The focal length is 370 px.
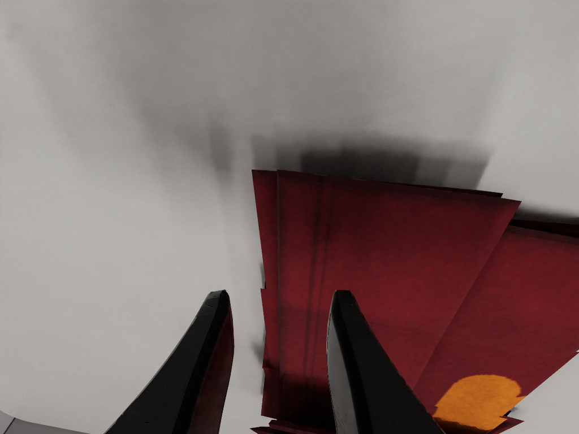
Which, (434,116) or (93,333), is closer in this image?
(434,116)

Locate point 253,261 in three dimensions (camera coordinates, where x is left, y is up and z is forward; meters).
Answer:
(0.018, -0.022, 0.187)

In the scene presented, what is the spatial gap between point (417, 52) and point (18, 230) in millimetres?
215

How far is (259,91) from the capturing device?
124 millimetres

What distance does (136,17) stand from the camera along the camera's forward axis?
114 millimetres

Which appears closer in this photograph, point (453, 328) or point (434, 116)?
point (434, 116)

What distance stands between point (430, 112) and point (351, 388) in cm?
8.7

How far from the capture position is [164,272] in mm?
206

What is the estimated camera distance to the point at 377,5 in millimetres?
101

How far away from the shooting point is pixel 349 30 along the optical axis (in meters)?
0.106

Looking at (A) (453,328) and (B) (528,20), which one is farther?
(A) (453,328)

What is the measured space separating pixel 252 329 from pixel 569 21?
0.680 feet

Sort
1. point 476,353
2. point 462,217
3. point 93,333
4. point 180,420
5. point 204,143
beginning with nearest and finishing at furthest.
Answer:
point 180,420 < point 462,217 < point 204,143 < point 476,353 < point 93,333

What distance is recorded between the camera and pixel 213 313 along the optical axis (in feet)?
0.313

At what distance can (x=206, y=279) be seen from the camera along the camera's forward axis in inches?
8.05

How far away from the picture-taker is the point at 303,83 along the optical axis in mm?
119

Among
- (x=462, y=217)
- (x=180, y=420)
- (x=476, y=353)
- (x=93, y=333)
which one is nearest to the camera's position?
(x=180, y=420)

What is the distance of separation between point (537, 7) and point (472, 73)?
0.021m

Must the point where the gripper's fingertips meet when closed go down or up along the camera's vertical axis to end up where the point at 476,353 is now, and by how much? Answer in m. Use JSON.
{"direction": "down", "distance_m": 0.039}

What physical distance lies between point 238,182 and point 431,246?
0.256 ft

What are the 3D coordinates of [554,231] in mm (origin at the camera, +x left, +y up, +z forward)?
(-95, -5, 133)

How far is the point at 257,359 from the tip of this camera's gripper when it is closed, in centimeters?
16.8

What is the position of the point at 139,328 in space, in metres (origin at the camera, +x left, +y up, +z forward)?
(0.104, -0.077, 0.259)

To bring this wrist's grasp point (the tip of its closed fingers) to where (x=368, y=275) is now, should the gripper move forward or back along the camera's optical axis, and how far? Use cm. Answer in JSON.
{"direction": "forward", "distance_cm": 3.4}

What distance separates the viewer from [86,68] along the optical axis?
0.422 ft

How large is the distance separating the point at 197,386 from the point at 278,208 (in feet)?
0.224

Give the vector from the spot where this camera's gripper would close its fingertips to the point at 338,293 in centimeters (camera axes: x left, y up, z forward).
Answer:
(-1.6, 0.8, -0.7)
